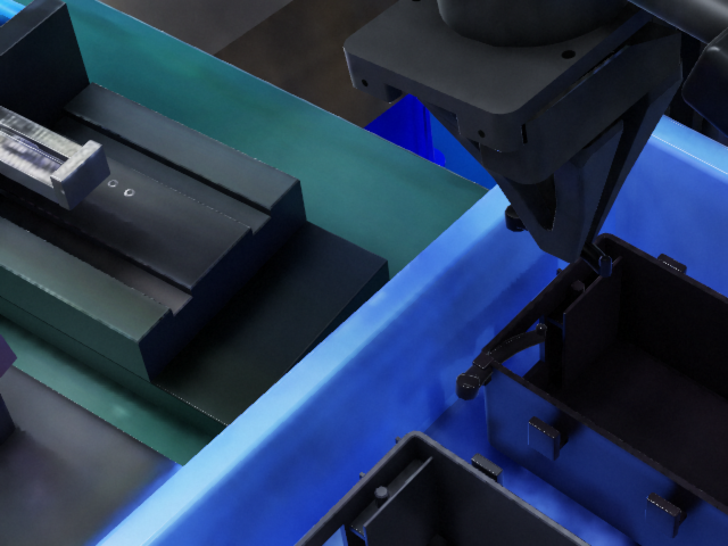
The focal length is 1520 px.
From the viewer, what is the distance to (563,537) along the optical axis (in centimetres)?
49.9

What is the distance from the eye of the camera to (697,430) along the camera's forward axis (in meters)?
0.58

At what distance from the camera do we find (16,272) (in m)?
0.62

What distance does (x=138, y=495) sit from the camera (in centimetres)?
52.4

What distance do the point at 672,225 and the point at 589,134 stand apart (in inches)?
7.91

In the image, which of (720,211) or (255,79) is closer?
(720,211)

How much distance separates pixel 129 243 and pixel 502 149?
0.26 meters

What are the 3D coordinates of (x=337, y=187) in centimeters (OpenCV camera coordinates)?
(-1.2, -4.0, 70.1)

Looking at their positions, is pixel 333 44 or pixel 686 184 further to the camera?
pixel 333 44

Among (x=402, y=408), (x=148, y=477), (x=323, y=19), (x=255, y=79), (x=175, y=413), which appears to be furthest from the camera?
(x=323, y=19)

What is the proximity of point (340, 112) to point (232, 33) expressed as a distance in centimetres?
28.5

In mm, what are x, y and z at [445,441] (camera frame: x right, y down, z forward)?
(32, 66, 594)

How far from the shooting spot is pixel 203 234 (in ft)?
2.07

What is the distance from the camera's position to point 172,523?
1.636 ft

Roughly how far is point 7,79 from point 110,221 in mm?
78

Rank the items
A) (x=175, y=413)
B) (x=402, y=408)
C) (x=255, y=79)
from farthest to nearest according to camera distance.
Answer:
(x=255, y=79) > (x=175, y=413) > (x=402, y=408)

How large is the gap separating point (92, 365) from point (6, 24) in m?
0.15

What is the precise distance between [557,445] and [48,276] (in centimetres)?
22.4

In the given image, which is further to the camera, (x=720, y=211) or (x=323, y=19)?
(x=323, y=19)

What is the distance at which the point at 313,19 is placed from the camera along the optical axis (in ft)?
4.56

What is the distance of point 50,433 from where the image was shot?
54.5 centimetres

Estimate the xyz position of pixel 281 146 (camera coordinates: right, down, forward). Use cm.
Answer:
(-3.9, -6.0, 72.2)

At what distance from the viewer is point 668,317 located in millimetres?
587
